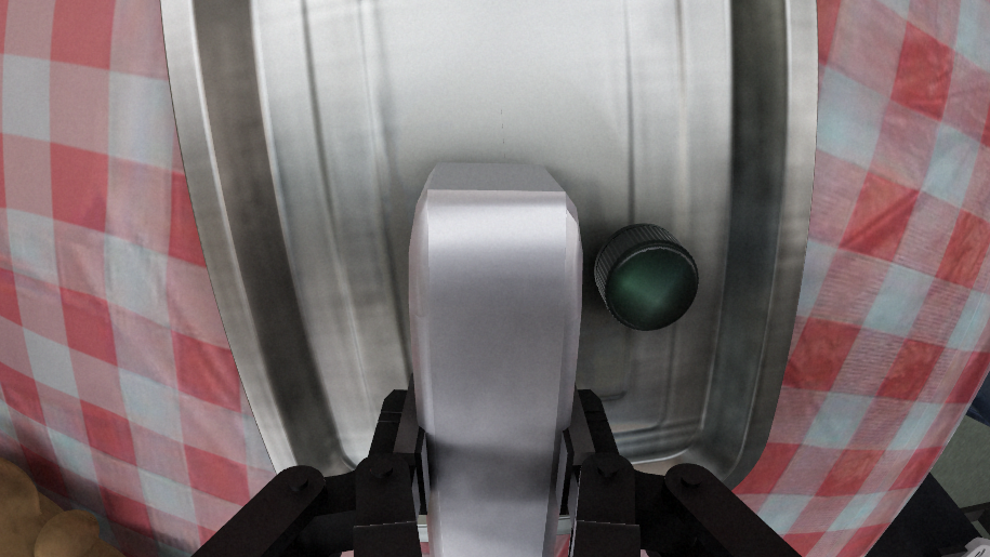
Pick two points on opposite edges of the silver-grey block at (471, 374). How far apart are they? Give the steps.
Real span ≈ 3.7 cm
Opposite edges: (413, 373), (575, 376)
Span in pixels = sqrt((575 - 413)^2 + (376 - 373)^2) = 162 px
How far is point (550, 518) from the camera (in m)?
0.135
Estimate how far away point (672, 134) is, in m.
0.149
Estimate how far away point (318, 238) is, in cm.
16.1
